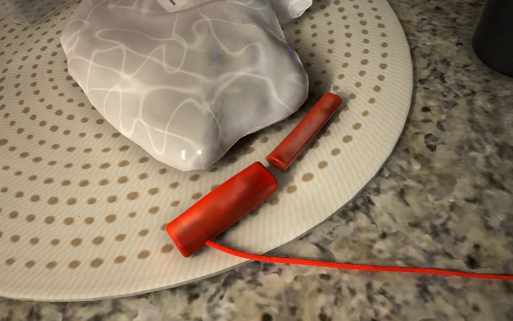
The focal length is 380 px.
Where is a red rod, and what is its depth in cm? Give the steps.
Location: (315, 119)
Edge pixels: (297, 124), (312, 138)
Size in pixels = sqrt((312 - 297)^2 + (138 - 124)^2) = 21 px
True size ≈ 1.2 cm
Distance = focal length * true size / size in pixels = 380 * 1.2 / 21 = 21.7 cm
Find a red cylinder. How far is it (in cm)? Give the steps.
Location: (262, 180)
Edge pixels: (174, 243), (269, 171)
Size in pixels = sqrt((269 - 174)^2 + (243 - 171)^2) = 119 px
True size ≈ 6.1 cm
Distance = focal length * true size / size in pixels = 380 * 6.1 / 119 = 19.5 cm
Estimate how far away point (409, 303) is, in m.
0.171
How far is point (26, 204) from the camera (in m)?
0.225
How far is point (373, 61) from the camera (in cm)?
27.0
